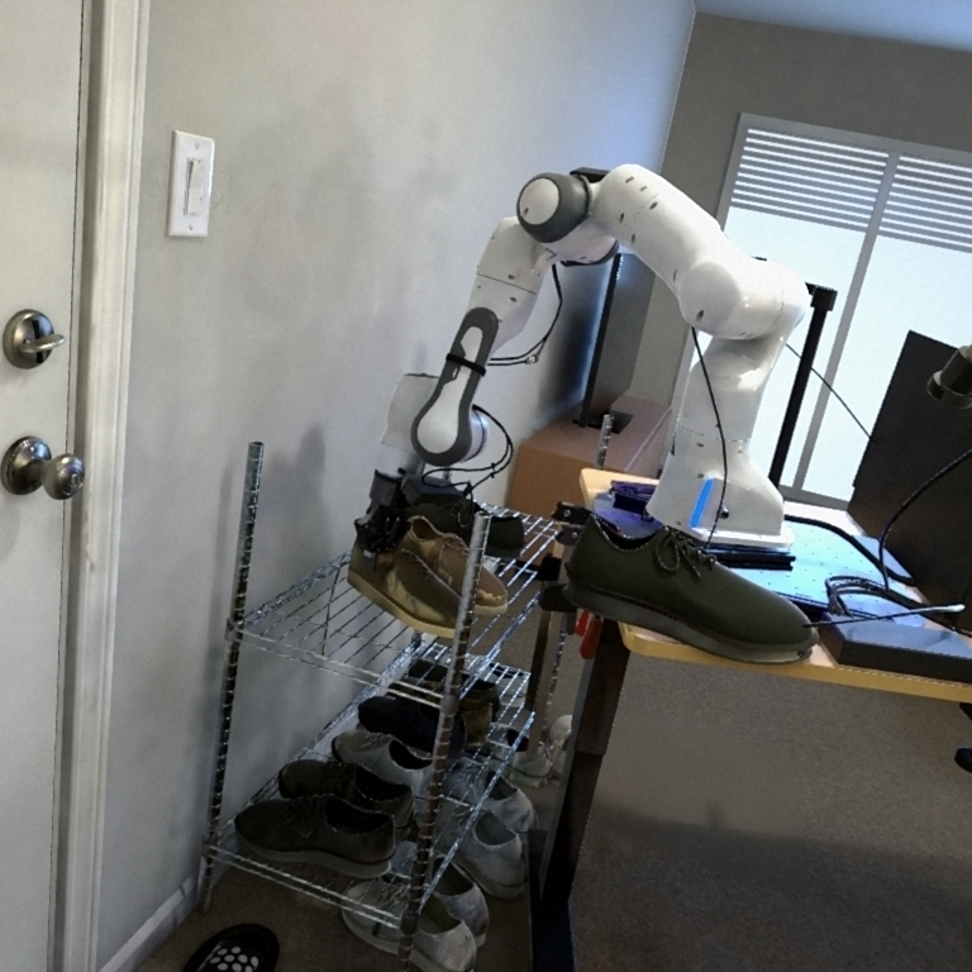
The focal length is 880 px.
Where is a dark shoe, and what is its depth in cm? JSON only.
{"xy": [271, 837], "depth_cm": 152.2}
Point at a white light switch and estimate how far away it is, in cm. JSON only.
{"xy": [177, 189], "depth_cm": 106.1}
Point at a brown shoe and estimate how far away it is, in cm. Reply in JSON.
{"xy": [400, 581], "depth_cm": 150.4}
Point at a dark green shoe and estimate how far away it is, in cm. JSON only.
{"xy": [598, 573], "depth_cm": 104.4}
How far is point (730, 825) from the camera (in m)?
2.123
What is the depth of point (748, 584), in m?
1.056
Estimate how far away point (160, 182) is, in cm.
103.9
